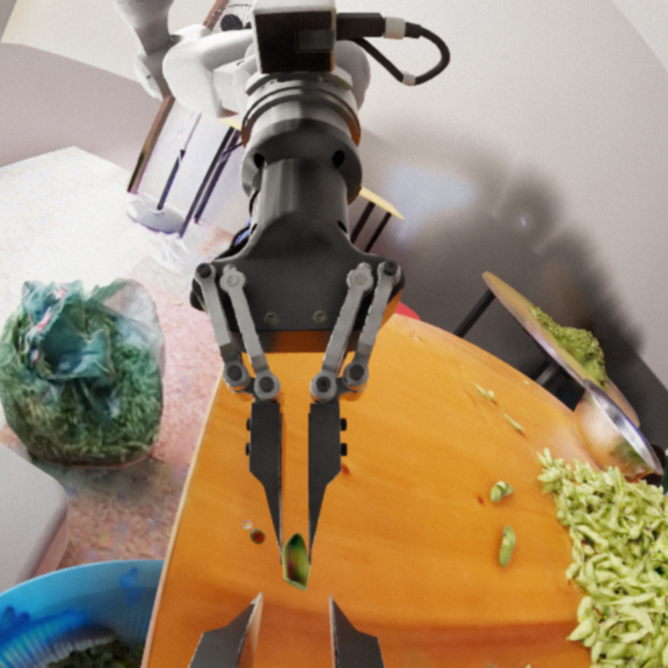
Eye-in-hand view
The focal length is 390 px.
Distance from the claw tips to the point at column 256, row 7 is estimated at 24.9 centimeters.
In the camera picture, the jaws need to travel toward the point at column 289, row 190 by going up.
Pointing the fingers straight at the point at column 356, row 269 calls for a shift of 2.4 centimeters to the right and 12.1 centimeters up.
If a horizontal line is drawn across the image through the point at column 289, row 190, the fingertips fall below it.
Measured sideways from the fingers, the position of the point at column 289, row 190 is 0.5 centimeters to the left.
